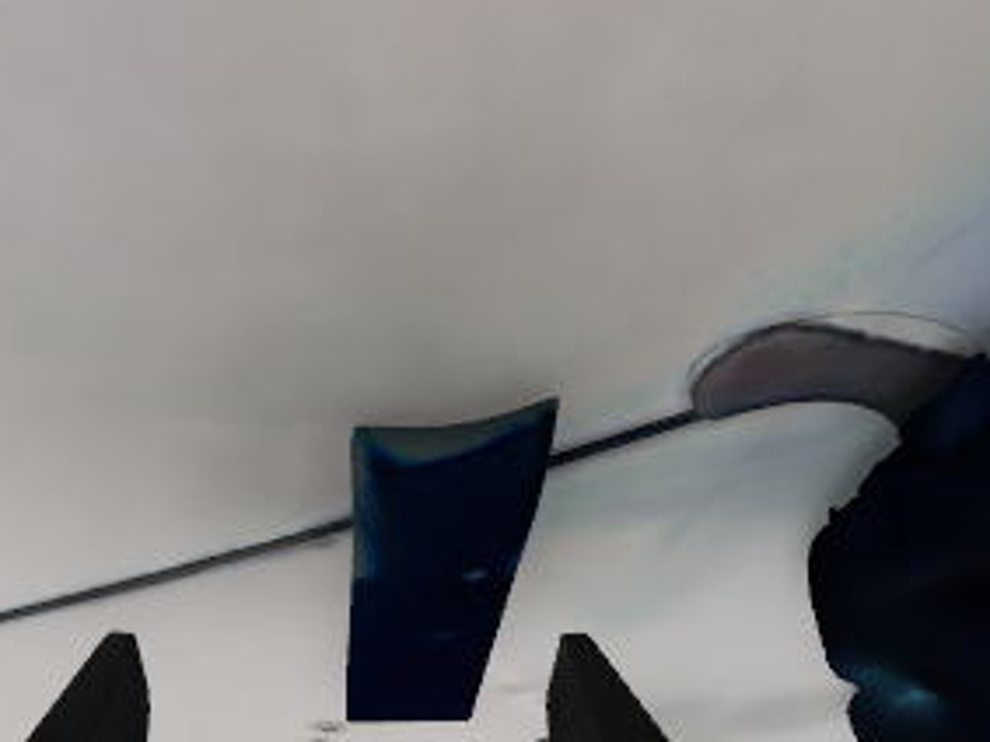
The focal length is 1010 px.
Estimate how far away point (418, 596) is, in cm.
13.8
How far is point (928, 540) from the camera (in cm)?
12.0
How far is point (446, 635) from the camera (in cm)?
14.8
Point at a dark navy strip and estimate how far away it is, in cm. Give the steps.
Position in the image: (411, 551)
Edges: (353, 558), (520, 561)
Size in pixels = √((520 − 353)² + (561 − 558)²) = 167 px
Physical size ≈ 2.2 cm
Depth = focal length × physical size ÷ size in pixels = 1010 × 2.2 ÷ 167 = 13.3 cm
